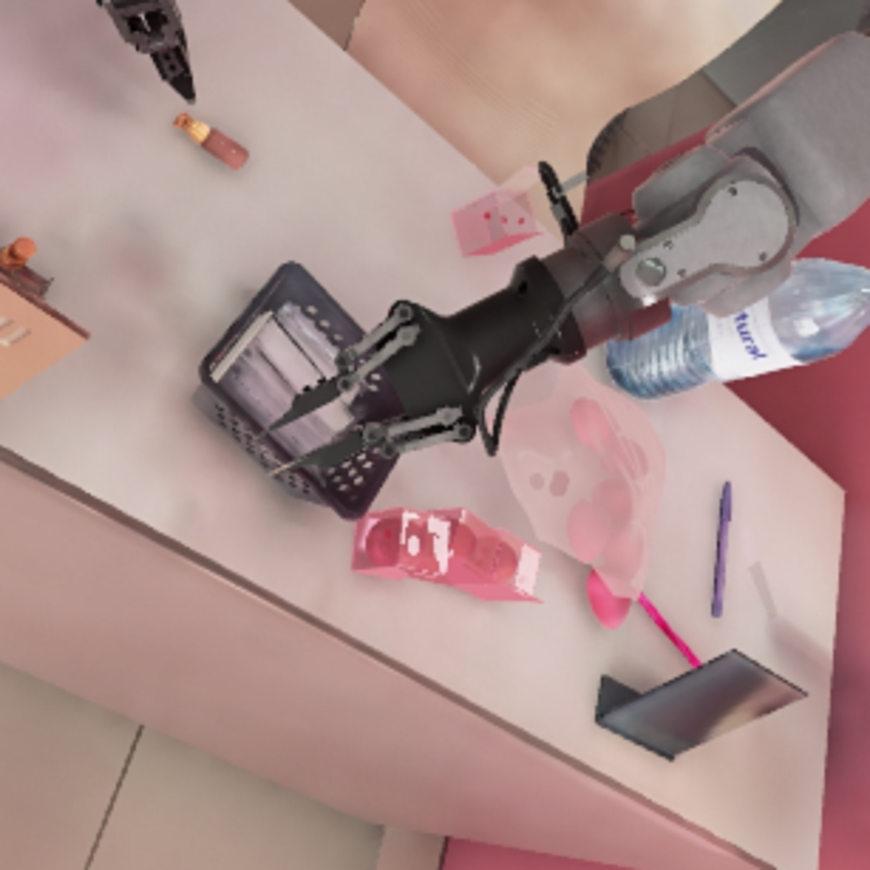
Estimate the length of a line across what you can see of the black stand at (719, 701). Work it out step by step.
Actual span ≈ 17.1 cm
Opposite edges: (601, 725), (798, 686)
Apparent span = √((798 - 601)² + (725 - 686)²) = 201 px
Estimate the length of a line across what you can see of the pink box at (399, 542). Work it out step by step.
Actual span ≈ 7.2 cm
Opposite edges: (354, 538), (447, 548)
Apparent span = √((447 - 354)² + (548 - 538)²) = 94 px
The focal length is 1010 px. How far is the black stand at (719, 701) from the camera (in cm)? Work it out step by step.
Depth = focal length × actual span / apparent span = 1010 × 17.1 / 201 = 85.9 cm
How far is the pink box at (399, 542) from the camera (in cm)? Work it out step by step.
Depth = focal length × actual span / apparent span = 1010 × 7.2 / 94 = 77.4 cm
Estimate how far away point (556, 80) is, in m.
1.68
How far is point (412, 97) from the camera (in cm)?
144.8
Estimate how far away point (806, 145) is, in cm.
63.4
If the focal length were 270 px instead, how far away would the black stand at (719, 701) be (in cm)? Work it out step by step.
Depth = focal length × actual span / apparent span = 270 × 17.1 / 201 = 23.0 cm
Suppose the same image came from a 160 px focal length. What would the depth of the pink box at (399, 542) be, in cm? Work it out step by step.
Depth = focal length × actual span / apparent span = 160 × 7.2 / 94 = 12.3 cm
